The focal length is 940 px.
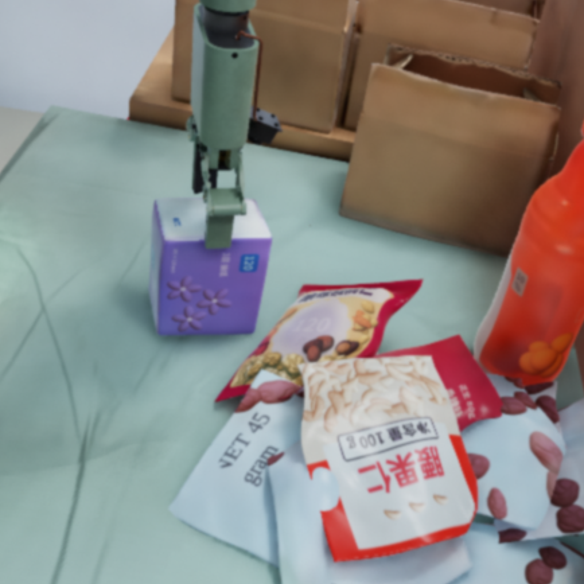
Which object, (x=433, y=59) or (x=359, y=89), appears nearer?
(x=433, y=59)

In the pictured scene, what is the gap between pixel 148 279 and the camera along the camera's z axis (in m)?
0.989

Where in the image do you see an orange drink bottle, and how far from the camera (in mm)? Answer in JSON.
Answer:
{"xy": [513, 335], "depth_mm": 878}

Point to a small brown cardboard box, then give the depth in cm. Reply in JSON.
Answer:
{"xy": [471, 151], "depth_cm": 102.9}

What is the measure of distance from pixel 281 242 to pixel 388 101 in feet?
0.651

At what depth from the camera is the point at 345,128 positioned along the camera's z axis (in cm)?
122.5

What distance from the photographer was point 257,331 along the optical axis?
946 millimetres

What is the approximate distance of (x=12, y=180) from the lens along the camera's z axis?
1100 millimetres

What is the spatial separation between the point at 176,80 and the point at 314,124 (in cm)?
18.8

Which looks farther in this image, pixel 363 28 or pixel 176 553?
pixel 363 28

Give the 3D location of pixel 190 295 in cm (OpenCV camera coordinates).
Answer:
(-9.5, 0.2, 89.1)

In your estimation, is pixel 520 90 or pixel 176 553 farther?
pixel 520 90

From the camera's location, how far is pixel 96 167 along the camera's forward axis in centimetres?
114.3

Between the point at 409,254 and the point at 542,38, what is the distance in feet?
1.195

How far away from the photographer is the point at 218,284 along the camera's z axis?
891 millimetres

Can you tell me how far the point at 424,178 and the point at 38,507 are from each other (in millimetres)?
549

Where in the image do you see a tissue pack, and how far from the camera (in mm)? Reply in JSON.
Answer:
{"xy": [225, 277], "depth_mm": 888}

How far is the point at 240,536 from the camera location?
0.751 m

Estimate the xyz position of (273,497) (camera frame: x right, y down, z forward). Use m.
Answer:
(-0.014, 0.158, 0.749)

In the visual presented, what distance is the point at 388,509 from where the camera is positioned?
0.735m
